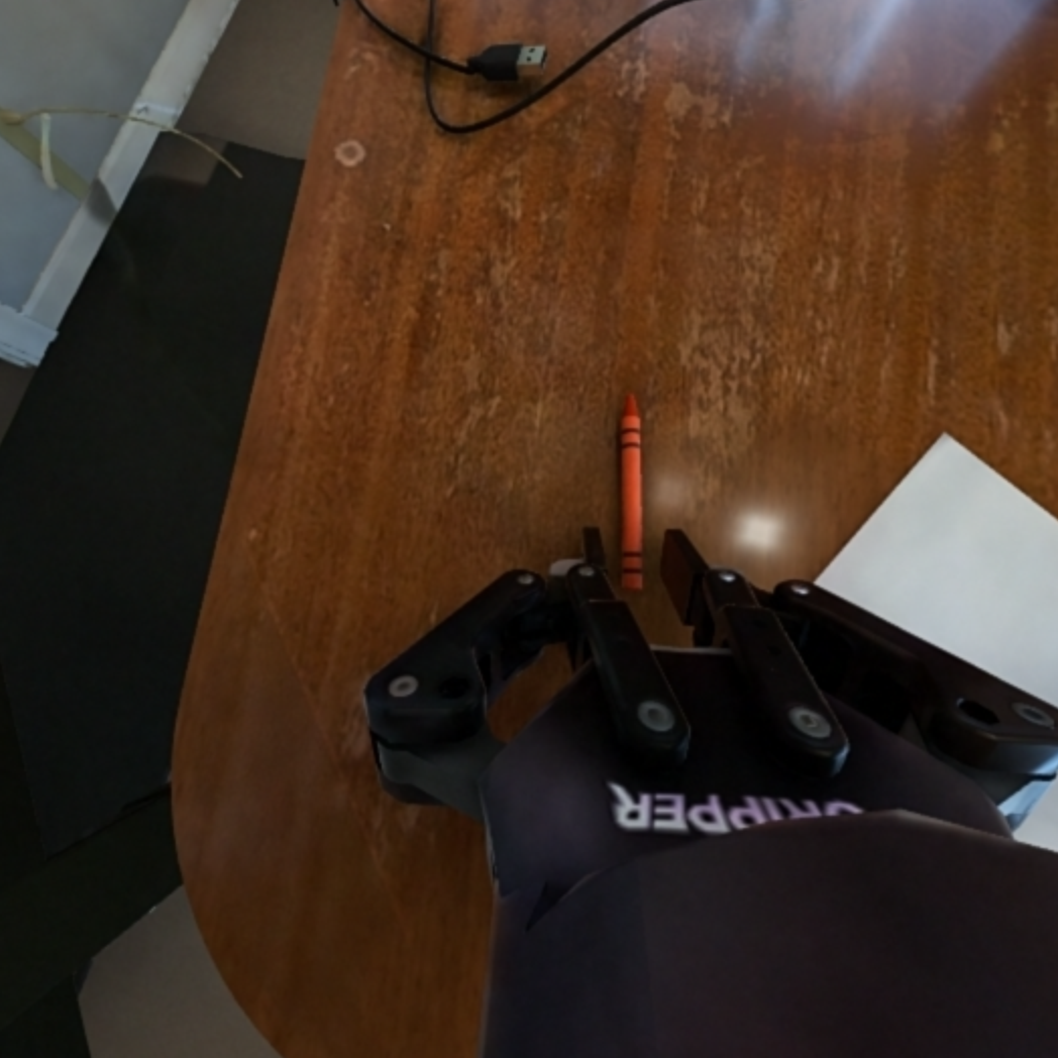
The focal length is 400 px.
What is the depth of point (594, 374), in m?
0.189
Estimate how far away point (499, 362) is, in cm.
19.1
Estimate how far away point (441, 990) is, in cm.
15.6
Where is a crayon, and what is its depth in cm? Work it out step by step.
Location: (630, 445)
Opposite edges: (631, 394), (631, 589)
Size in the image = 589 - 394 = 195 px
Physical size ≈ 8.6 cm
Distance = focal length · physical size / size in the image = 400 · 8.6 / 195 = 17.6 cm
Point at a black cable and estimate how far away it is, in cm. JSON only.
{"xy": [511, 55], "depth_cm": 19.6}
